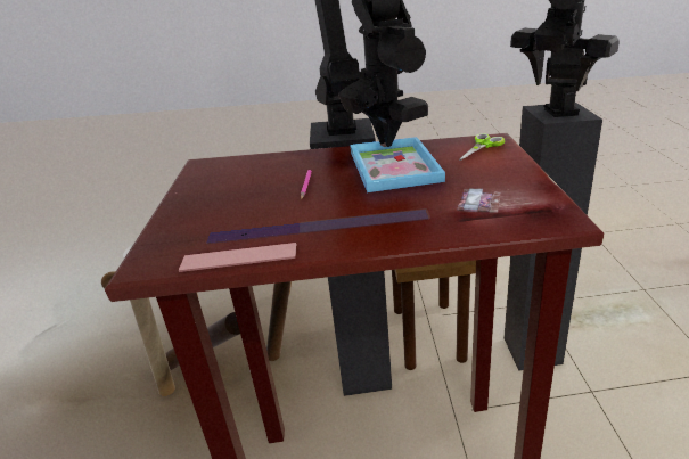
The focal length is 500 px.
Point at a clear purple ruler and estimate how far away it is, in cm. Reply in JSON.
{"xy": [255, 231], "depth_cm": 73.1}
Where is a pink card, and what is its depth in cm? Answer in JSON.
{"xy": [212, 262], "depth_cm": 66.2}
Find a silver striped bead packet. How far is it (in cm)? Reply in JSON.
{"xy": [476, 204], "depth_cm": 78.0}
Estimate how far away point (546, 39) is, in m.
0.854
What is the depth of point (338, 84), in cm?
102.6
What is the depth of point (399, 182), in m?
0.844
